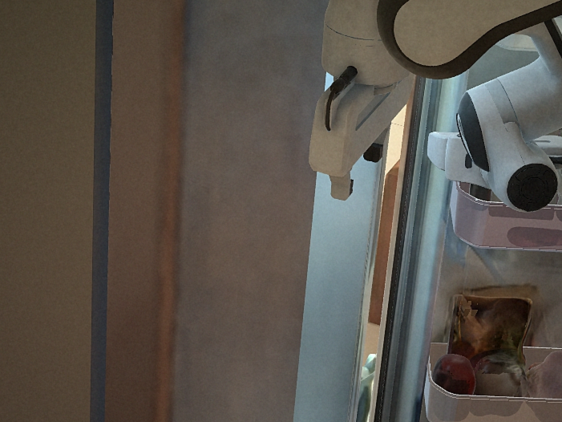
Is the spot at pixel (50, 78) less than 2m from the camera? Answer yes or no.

yes

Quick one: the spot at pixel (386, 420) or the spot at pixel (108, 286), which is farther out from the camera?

The spot at pixel (386, 420) is further away.

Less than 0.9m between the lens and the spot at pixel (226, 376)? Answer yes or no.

no

